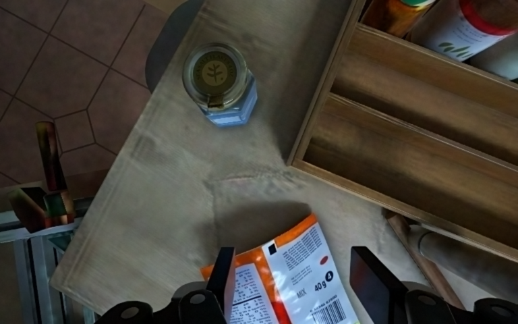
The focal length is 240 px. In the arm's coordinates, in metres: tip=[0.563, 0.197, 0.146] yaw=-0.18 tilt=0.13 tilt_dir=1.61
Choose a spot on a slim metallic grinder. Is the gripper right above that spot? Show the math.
Slim metallic grinder: at (475, 268)
Going straight down, the gripper lands at: (278, 215)
Gap right in the picture ≈ 0.125 m
Gap up in the picture ≈ -0.017 m
Picture right, in the arm's axes = (cos(yaw), sin(yaw)) = (cos(-0.18), sin(-0.18)) = (0.984, -0.179)
Picture up, in the arm's axes = (-sin(yaw), cos(yaw)) = (0.179, 0.984)
Move = gap right × picture right + gap up × picture up = 0.125 × (0.984, -0.179) + (-0.017) × (0.179, 0.984) = (0.120, -0.039) m
New position = tip + move = (0.563, 0.197) + (0.120, -0.039) = (0.683, 0.158) m
Distance to move = √(0.120² + (-0.039)²) = 0.126 m
Lined up (within 0.02 m)? 0.126 ≥ 0.02, so no
